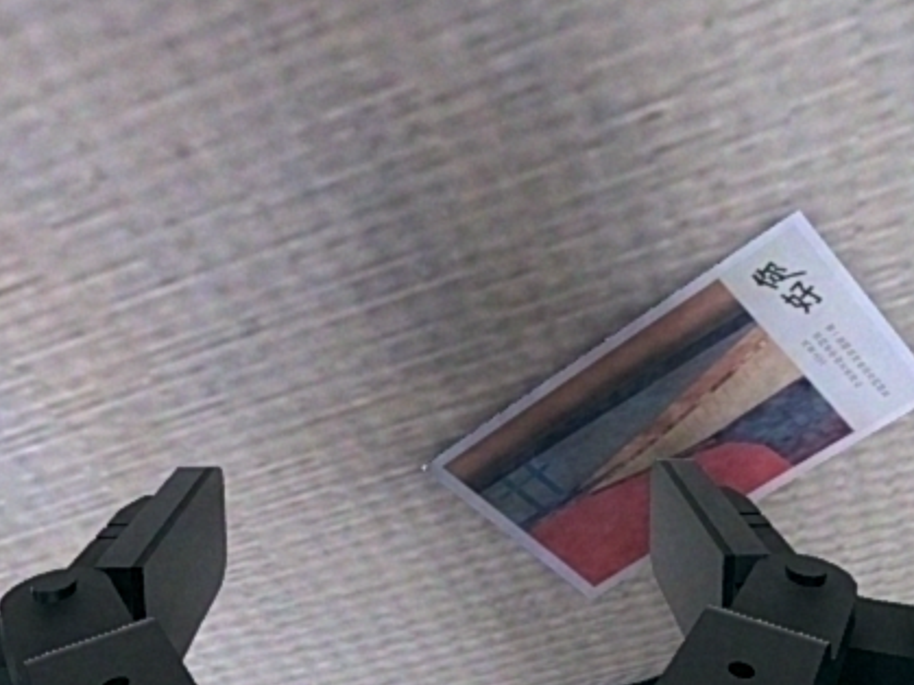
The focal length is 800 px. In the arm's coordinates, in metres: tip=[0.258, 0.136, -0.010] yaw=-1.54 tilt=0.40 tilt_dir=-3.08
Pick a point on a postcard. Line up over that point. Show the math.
Postcard: pixel (568, 465)
Going straight down, the gripper lands at: (438, 258)
Error right in the picture ≈ 0.043 m
Error up in the picture ≈ -0.077 m
Picture right, in the arm's axes = (cos(yaw), sin(yaw)) = (cos(-1.54), sin(-1.54)) = (0.031, -1.000)
Picture up, in the arm's axes = (-sin(yaw), cos(yaw)) = (1.000, 0.031)
Move = error right · picture right + error up · picture up = 0.043 · (0.031, -1.000) + (-0.077) · (1.000, 0.031) = (-0.076, -0.045) m
New position = tip + move = (0.258, 0.136) + (-0.076, -0.045) = (0.182, 0.091) m
Length of the move = √((-0.076)² + (-0.045)²) = 0.088 m
Lined up before the move (within 0.02 m)? 0.088 ≥ 0.02, so no
